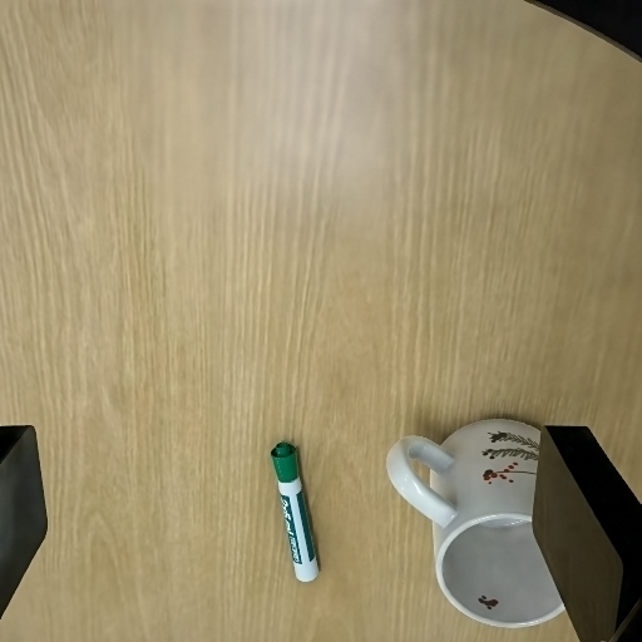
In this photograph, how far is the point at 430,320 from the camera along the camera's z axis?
1.694 feet

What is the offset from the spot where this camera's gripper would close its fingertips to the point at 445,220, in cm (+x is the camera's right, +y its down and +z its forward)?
(8.5, -8.7, 34.3)

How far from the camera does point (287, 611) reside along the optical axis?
0.64m

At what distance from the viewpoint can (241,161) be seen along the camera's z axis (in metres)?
0.49

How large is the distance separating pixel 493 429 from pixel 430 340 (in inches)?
2.93

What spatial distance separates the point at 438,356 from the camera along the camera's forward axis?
0.53 metres

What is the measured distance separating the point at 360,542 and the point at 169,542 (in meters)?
0.16

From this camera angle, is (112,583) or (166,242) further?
(112,583)

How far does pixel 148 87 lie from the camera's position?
1.575 ft

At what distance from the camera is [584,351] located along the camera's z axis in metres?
0.51

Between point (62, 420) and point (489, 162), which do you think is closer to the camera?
point (489, 162)

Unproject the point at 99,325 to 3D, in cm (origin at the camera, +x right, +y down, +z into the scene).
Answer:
(-16.1, 0.3, 55.6)

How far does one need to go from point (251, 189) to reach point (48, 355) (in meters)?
0.21

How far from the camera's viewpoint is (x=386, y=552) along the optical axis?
602mm

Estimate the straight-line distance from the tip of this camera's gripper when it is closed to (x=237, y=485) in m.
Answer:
0.47

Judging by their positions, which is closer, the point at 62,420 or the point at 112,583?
the point at 62,420

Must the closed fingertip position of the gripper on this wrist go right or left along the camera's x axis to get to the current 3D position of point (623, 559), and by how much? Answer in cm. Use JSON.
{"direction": "right", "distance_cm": 4.3}

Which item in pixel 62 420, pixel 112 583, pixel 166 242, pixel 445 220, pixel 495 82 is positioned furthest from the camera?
pixel 112 583

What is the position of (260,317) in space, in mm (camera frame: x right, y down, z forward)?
(-43, -2, 534)

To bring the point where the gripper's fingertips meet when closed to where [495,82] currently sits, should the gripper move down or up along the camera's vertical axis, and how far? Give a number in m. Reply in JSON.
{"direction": "up", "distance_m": 0.163}

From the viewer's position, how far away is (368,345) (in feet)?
1.74

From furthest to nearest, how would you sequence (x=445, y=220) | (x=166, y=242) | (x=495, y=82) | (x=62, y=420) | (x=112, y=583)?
1. (x=112, y=583)
2. (x=62, y=420)
3. (x=166, y=242)
4. (x=445, y=220)
5. (x=495, y=82)

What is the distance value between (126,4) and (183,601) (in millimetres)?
474

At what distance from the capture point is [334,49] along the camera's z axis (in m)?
0.46

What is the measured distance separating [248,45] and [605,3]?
2.645ft

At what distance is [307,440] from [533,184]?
0.24 meters

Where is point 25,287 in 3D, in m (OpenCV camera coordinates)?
(-0.214, -0.024, 0.552)
